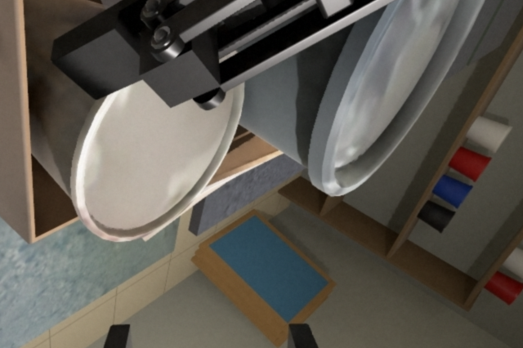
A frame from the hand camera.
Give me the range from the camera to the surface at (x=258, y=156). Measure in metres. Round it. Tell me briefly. Close to 0.41 meters.
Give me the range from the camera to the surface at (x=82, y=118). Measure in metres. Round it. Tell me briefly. Close to 0.22 meters.
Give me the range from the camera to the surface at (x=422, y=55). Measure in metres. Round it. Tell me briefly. Close to 0.35 meters.
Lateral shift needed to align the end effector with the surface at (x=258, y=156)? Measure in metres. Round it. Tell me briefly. Looks like 0.05 meters right.
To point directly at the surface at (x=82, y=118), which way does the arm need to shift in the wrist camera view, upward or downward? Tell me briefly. Up, as the camera sees it.
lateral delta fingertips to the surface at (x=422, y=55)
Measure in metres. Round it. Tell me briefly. Probably 0.16 meters right.
